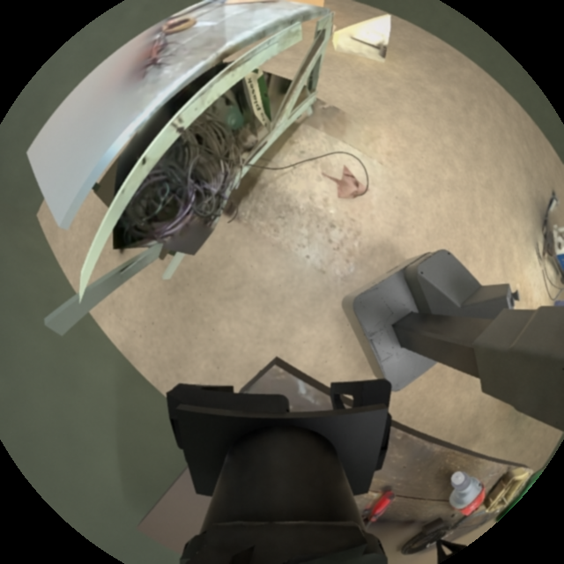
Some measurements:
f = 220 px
<question>Does point (441, 328) appear deeper in the image than point (242, 88)? Return a boolean.</question>
<answer>false</answer>
<question>Does point (407, 345) appear deeper in the image than point (370, 415)? Return a boolean.</question>
<answer>true</answer>
<question>Does point (404, 307) appear deeper in the image than point (337, 426)? Return a boolean.</question>
<answer>true</answer>
<question>From point (407, 345), how far is point (441, 328)?</question>
<answer>Approximately 24.1 cm.</answer>
<question>Looking at this photo, what's the depth of point (248, 121)?</question>
<answer>Roughly 83.4 cm from the viewpoint.</answer>
<question>Judging from the image, how far is point (404, 307) from point (248, 121)?</question>
<answer>It's about 109.8 cm.</answer>
<question>Not the pixel distance, the real one: how far is point (370, 415) from point (337, 426)?</question>
<answer>~1.6 cm</answer>
